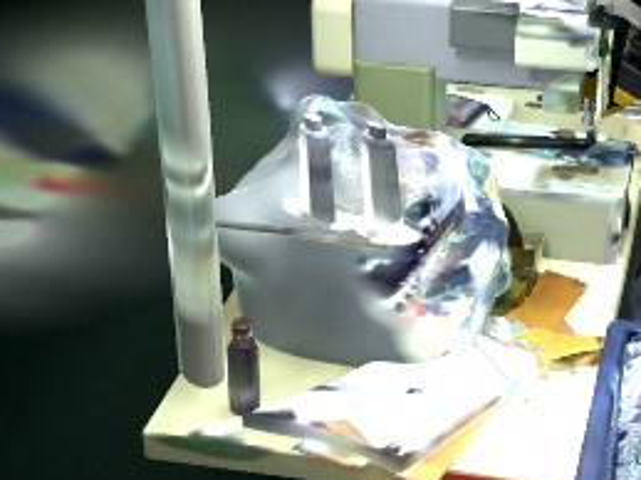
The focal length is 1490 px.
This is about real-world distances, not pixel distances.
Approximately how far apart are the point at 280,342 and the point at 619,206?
0.55 m

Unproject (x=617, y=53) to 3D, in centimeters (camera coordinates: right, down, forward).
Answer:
(50.6, -32.0, 253.0)

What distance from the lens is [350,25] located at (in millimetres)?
2246

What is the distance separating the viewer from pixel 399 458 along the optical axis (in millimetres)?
1780

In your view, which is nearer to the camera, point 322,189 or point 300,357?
point 322,189

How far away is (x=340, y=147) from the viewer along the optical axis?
2001 millimetres

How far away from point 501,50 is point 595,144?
9.53 inches

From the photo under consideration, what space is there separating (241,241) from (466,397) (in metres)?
0.36

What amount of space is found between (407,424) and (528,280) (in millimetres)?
389

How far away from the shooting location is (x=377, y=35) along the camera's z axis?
2247mm

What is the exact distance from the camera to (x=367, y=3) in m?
2.23

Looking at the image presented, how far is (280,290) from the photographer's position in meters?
1.98

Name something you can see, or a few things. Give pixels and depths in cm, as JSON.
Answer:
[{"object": "sewing machine", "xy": [548, 184], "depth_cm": 221.5}, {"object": "tall pale grey cylinder", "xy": [174, 58], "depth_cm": 173.3}, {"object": "white papers", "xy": [426, 404], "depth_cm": 188.0}]

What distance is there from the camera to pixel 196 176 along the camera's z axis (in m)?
1.81

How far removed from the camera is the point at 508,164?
227.7 cm

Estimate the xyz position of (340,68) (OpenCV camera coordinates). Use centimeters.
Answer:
(3.1, -26.0, 228.3)

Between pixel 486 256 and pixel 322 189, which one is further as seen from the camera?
pixel 486 256

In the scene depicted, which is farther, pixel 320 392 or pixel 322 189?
pixel 320 392
